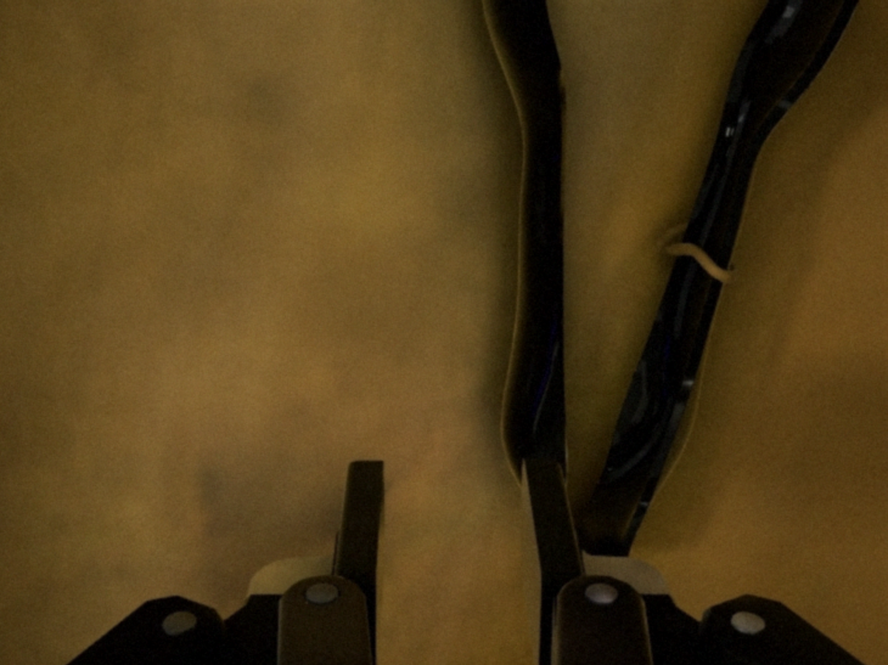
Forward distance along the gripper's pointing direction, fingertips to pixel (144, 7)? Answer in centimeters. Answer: 4.0 centimeters
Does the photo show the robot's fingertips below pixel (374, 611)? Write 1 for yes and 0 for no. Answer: 0
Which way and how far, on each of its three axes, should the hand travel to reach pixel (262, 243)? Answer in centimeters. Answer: left 3.9 centimeters, then up 3.4 centimeters, then forward 4.8 centimeters
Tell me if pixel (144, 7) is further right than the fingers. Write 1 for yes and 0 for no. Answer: 0
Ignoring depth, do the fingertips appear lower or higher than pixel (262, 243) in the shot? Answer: lower
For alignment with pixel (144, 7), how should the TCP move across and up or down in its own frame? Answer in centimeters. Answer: left 5.7 centimeters, then up 8.2 centimeters
